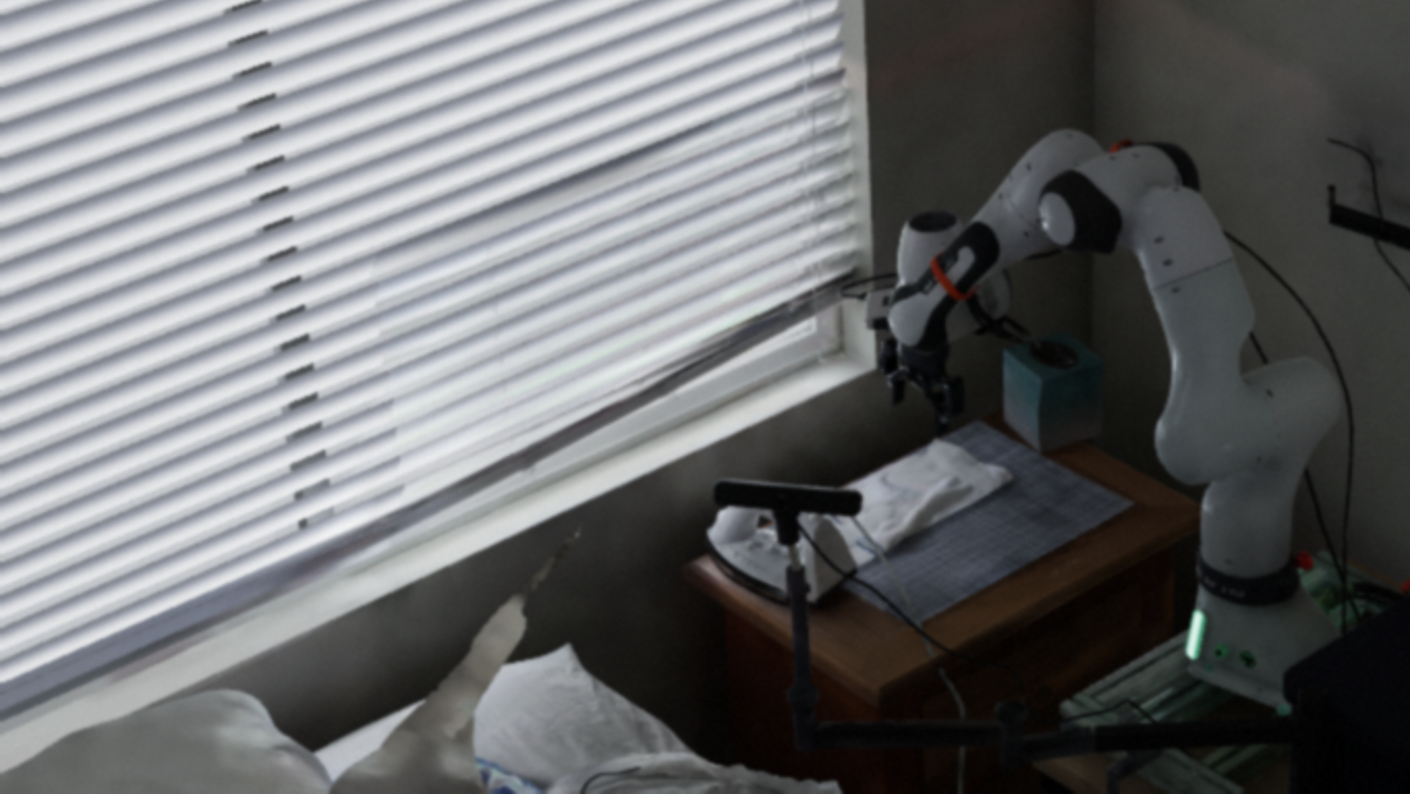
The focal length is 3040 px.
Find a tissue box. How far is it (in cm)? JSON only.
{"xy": [1052, 374], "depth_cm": 454.0}
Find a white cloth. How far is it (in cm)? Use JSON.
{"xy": [888, 513], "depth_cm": 444.1}
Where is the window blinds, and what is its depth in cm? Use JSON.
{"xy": [231, 596], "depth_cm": 400.1}
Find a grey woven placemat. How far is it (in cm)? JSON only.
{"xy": [975, 537], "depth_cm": 439.4}
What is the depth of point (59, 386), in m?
3.724
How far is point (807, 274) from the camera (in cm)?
448.1
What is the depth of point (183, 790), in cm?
354.6
